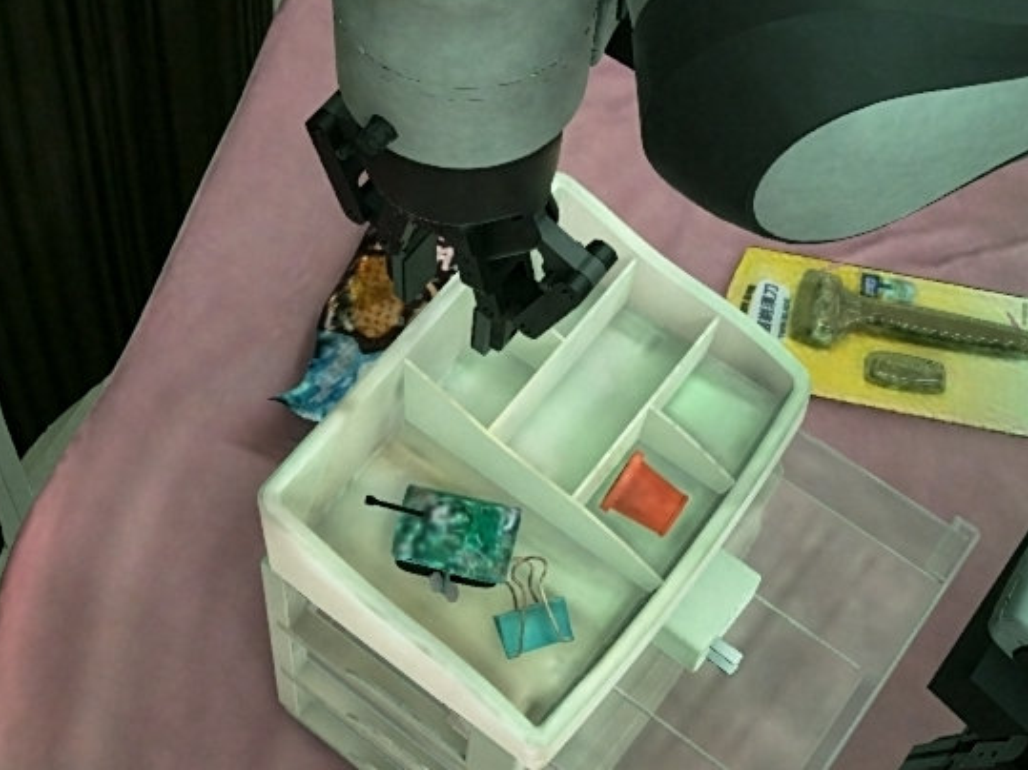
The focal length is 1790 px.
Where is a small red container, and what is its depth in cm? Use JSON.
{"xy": [647, 500], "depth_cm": 75.6}
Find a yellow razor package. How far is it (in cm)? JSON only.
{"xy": [891, 364], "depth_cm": 102.7}
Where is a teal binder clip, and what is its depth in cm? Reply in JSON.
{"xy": [550, 614], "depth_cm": 73.7}
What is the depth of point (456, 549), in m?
0.74
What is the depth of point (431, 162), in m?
0.60
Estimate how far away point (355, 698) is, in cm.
85.7
